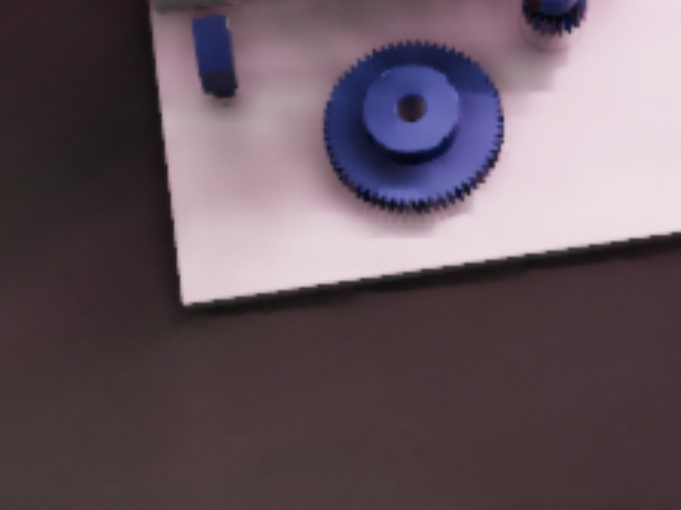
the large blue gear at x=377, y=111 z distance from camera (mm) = 1163
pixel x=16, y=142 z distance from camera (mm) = 1201
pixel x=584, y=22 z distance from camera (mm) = 1192
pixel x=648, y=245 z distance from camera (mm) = 1164
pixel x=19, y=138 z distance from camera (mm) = 1201
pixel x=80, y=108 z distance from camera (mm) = 1204
